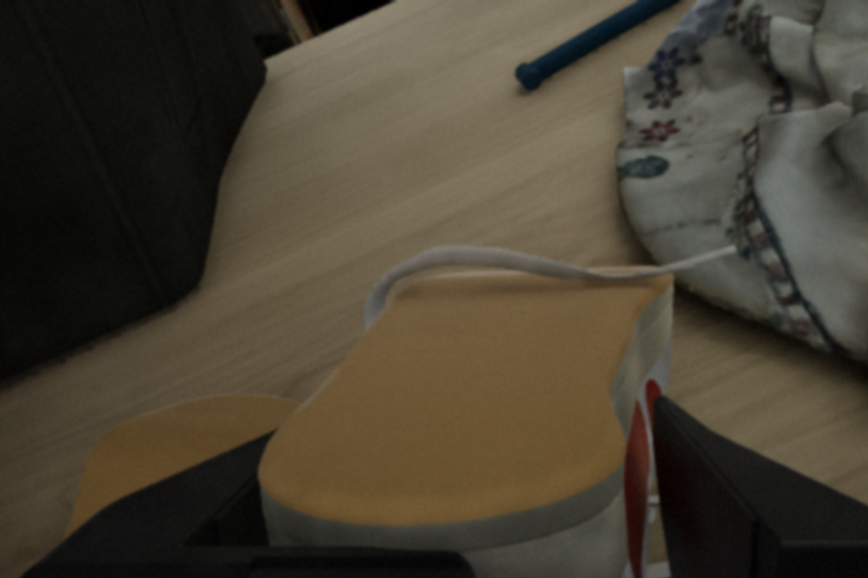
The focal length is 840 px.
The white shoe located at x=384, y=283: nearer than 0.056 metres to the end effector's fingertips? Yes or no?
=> No.
